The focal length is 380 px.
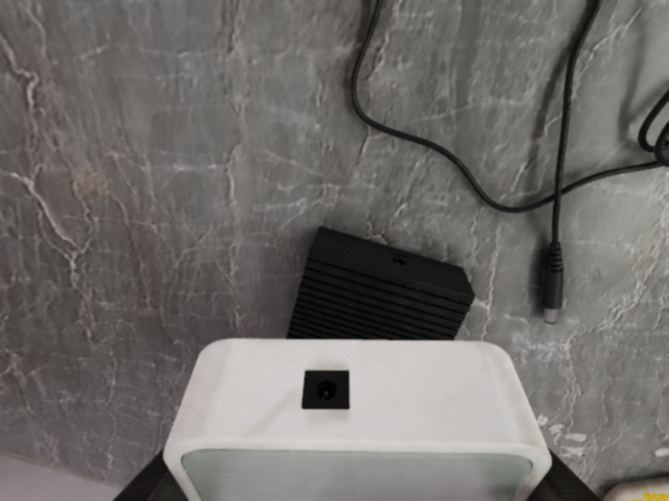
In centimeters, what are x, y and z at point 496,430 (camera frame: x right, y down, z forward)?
(2.7, 3.0, 6.4)

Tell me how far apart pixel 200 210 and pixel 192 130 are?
0.035 metres

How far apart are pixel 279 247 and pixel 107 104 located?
0.308ft

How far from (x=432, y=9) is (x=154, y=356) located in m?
0.213

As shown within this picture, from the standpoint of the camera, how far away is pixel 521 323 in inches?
7.07

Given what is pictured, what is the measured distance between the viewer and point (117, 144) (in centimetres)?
16.7

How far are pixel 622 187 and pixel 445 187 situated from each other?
0.222ft

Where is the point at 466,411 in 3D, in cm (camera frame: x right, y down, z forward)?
(2.3, 2.8, 6.7)

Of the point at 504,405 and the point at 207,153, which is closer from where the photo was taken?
the point at 504,405

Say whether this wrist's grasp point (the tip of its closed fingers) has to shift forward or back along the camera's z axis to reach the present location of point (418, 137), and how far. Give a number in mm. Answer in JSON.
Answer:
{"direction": "forward", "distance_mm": 51}

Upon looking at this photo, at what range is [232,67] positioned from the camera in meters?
0.149

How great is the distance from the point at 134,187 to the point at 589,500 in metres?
0.188

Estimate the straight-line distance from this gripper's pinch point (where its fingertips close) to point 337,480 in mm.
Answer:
27

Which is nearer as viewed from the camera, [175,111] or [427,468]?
[427,468]

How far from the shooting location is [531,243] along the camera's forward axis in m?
0.164

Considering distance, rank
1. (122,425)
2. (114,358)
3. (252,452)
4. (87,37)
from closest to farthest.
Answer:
(252,452)
(87,37)
(114,358)
(122,425)

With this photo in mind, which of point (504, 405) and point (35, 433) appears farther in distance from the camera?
point (35, 433)

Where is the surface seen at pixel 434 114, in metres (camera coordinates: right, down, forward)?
(0.039, -0.053, 0.148)

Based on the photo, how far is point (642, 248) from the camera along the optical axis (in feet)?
0.522

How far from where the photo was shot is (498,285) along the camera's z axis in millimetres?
173

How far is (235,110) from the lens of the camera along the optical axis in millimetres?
156

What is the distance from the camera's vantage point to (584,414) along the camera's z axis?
19.7 centimetres

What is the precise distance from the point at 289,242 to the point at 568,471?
131 mm

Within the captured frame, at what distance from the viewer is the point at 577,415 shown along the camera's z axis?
0.648 ft

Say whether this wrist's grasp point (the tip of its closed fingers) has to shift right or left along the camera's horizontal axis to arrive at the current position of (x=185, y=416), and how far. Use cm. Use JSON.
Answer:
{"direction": "left", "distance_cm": 3.1}

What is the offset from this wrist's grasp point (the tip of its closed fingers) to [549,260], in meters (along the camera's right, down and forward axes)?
(0.085, -0.044, 0.061)

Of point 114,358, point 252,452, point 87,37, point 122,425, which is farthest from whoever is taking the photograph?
point 122,425
